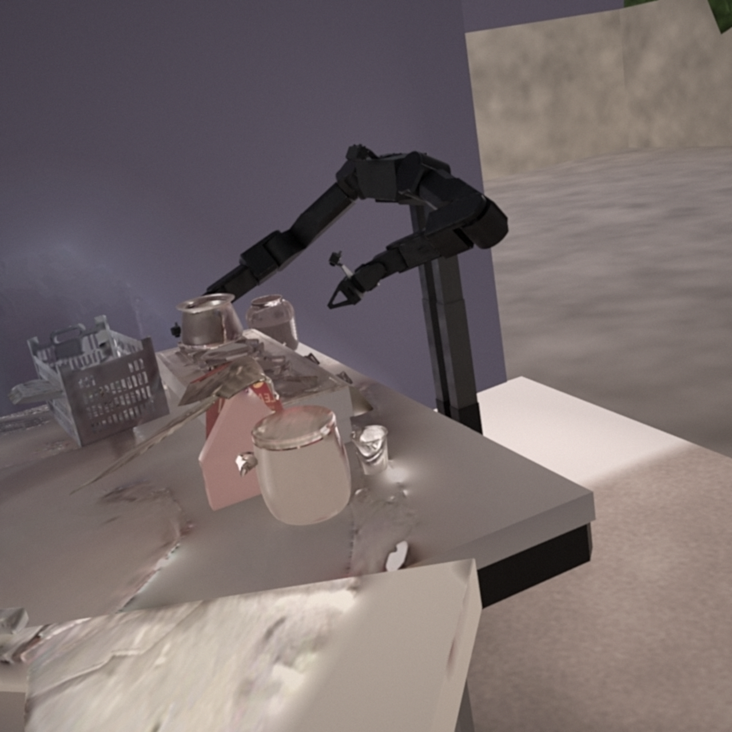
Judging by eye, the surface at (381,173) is 2.44 m from the camera.
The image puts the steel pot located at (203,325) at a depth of 2.31 m.
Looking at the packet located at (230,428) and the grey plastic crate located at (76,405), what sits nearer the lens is the packet.
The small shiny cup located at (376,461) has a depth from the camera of 1.79 m.
